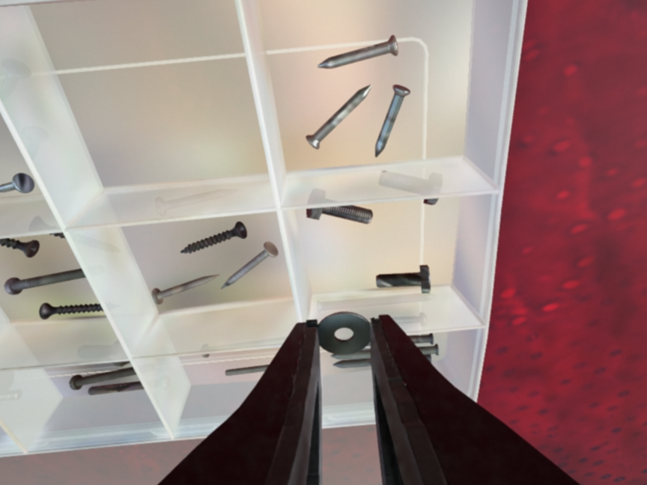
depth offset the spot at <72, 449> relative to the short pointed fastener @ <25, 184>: 3.8 cm
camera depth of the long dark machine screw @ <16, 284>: 14.7 cm
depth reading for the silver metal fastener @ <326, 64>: 10.8 cm
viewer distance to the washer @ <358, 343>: 10.0 cm
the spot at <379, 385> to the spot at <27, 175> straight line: 12.4 cm
